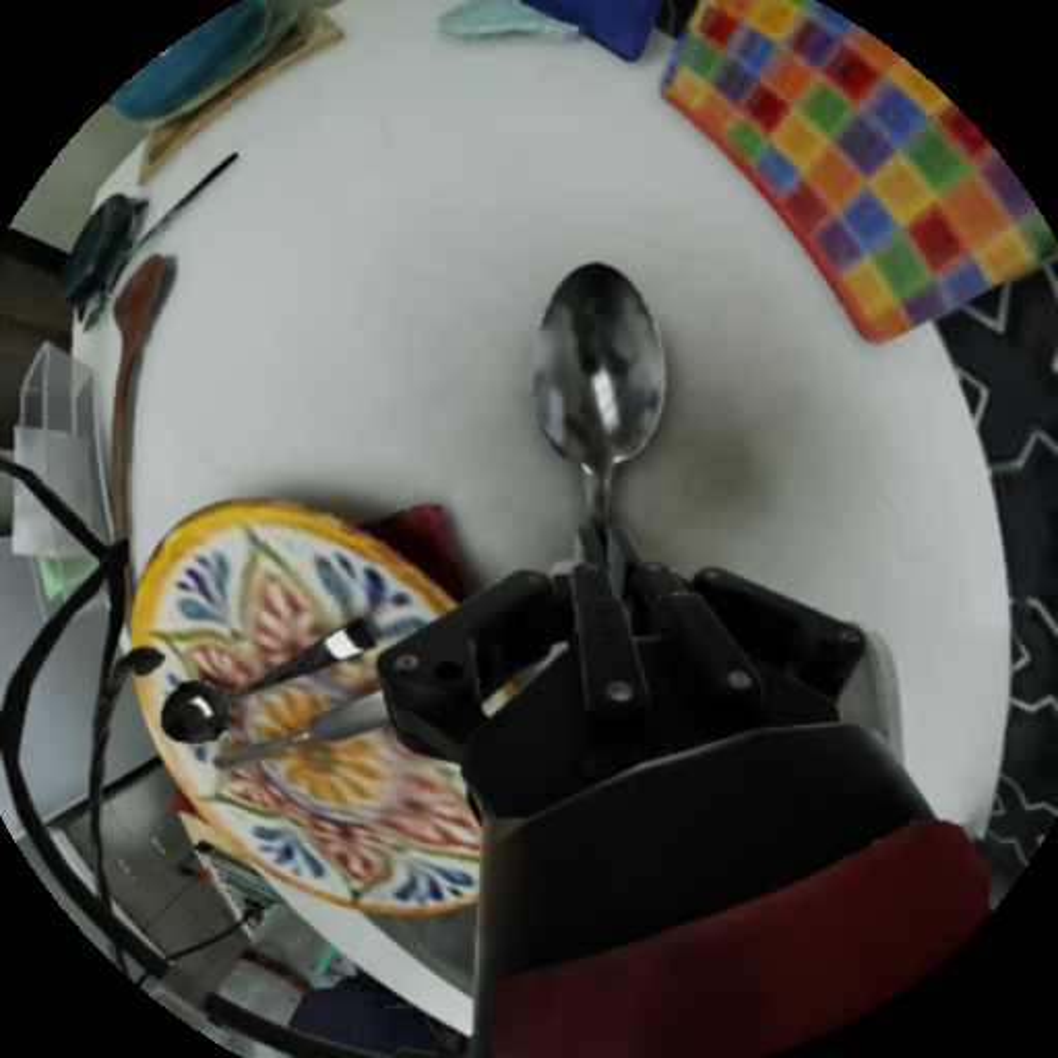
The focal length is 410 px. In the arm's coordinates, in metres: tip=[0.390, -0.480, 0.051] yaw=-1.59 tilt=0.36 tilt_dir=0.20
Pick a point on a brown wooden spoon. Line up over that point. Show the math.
Brown wooden spoon: pixel (133, 327)
Where the gripper would land: (595, 544)
Offset right in the image ≈ -0.343 m
Offset up in the image ≈ 0.165 m
Image right, in the arm's axes = (cos(yaw), sin(yaw)) = (cos(-1.59), sin(-1.59)) = (-0.019, -1.000)
Image up, in the arm's axes = (-sin(yaw), cos(yaw)) = (1.000, -0.019)
Move = offset right × image right + offset up × image up = -0.343 × (-0.019, -1.000) + 0.165 × (1.000, -0.019) = (0.172, 0.340) m
New position = tip + move = (0.390, -0.480) + (0.172, 0.340) = (0.562, -0.140) m
Length of the move = √(0.172² + 0.340²) = 0.381 m
Lined up already (within 0.02 m)? 0.381 ≥ 0.02, so no
